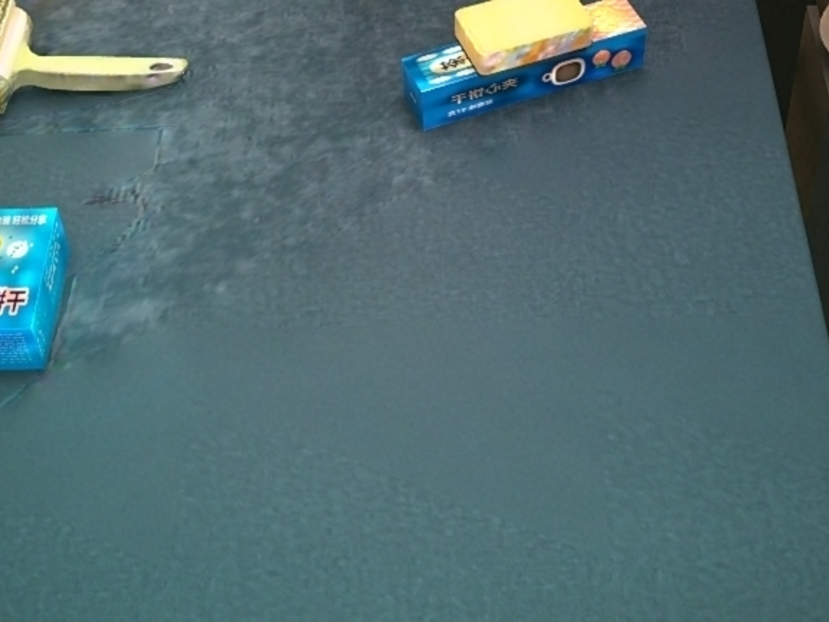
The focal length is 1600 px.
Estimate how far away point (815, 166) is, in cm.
153.6
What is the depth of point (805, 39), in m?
1.566
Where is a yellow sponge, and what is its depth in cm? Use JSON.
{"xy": [550, 26], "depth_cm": 143.7}
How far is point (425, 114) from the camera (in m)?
1.453
